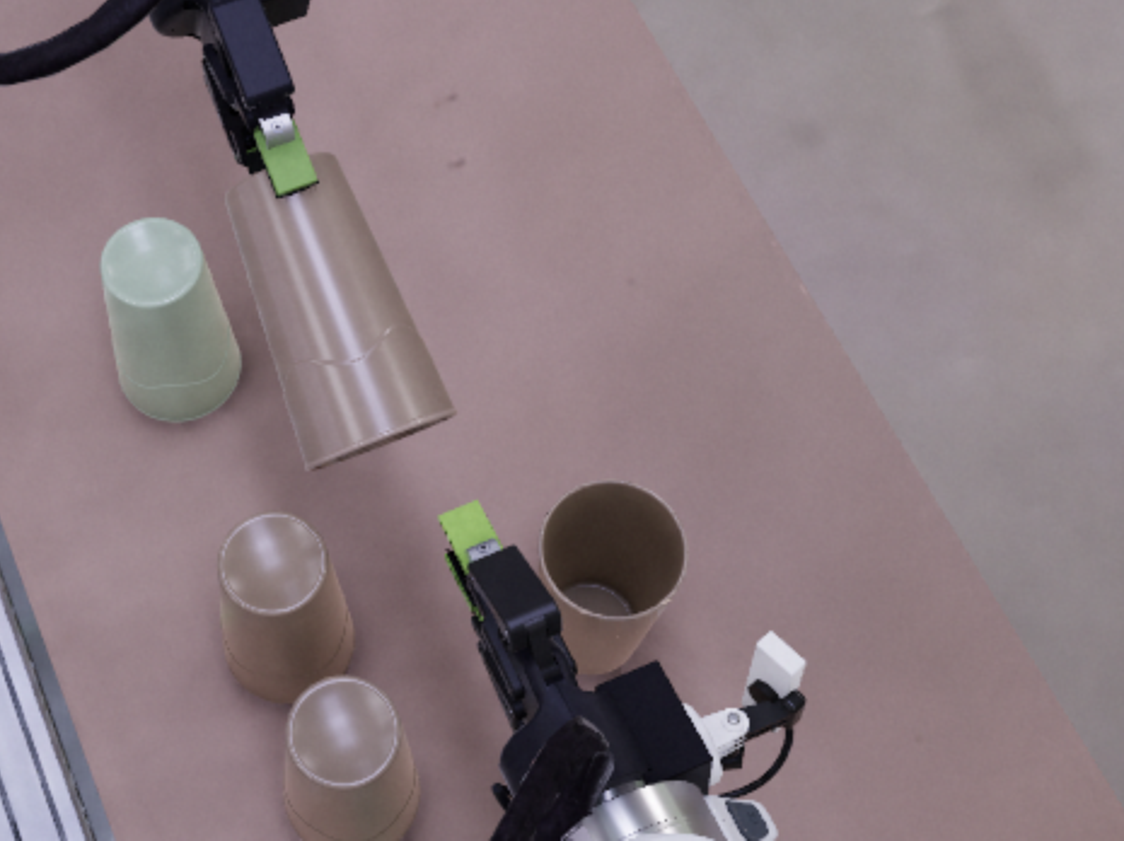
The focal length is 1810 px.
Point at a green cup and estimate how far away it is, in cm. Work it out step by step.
Position in the image: (153, 262)
Edges: (111, 338), (219, 302)
Size in pixels = sqrt((219 - 111)**2 + (338 - 302)**2) = 114 px
Actual size ~ 8.0 cm
Distance from the camera = focal length * actual size / size in pixels = 1810 * 8.0 / 114 = 127.0 cm
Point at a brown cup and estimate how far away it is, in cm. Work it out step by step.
Position in the image: (332, 334)
Edges: (289, 196), (383, 446)
Size in pixels = sqrt((383 - 289)**2 + (446 - 196)**2) = 267 px
Actual size ~ 14.5 cm
Distance from the camera = focal length * actual size / size in pixels = 1810 * 14.5 / 267 = 98.3 cm
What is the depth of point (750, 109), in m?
2.444
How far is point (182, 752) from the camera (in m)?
1.192
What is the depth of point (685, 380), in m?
1.298
